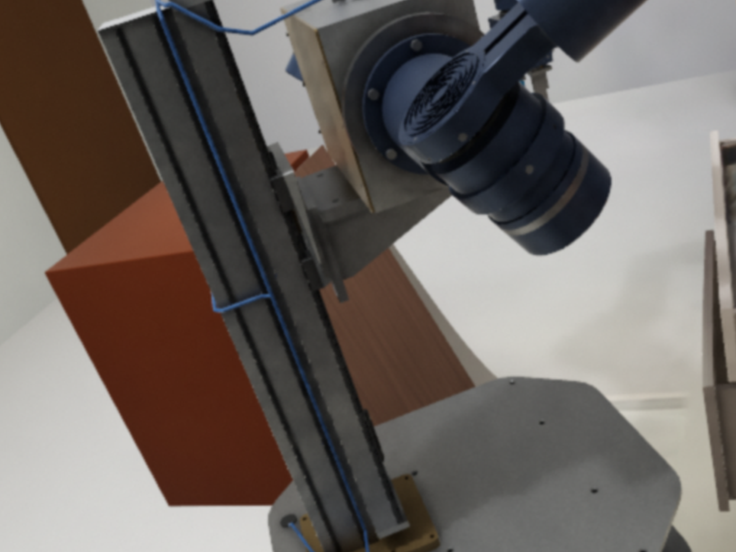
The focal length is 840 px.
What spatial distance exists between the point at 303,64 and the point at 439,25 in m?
0.289

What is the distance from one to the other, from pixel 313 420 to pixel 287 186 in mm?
346

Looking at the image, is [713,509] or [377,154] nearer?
[377,154]

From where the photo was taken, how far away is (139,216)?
6.821 ft

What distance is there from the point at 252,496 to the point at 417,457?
80.1 cm

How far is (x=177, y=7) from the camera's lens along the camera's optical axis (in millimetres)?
869

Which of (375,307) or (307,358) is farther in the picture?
(375,307)

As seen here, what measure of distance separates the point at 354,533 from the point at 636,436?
0.458 metres

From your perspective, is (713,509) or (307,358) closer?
(307,358)

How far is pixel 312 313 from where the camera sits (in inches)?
40.78

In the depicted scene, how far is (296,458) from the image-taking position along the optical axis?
44.91 inches

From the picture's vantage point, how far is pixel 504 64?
0.588 metres

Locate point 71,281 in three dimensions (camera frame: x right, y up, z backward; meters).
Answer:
(-0.652, -0.014, -1.894)

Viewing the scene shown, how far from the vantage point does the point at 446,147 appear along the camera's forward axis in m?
0.607

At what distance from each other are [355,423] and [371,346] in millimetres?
807

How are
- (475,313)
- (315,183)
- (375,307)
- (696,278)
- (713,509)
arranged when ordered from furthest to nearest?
1. (475,313)
2. (696,278)
3. (375,307)
4. (713,509)
5. (315,183)

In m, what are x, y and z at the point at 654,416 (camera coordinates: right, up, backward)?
(0.670, -0.329, -1.928)

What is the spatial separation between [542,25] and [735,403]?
74.8 cm

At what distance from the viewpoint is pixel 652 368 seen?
82.35 inches

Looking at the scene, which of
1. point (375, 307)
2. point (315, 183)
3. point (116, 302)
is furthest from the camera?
point (375, 307)

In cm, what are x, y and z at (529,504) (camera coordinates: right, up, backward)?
(23.7, -33.7, -121.5)

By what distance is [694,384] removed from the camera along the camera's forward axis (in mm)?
1986

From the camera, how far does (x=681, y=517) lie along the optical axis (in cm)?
163.1
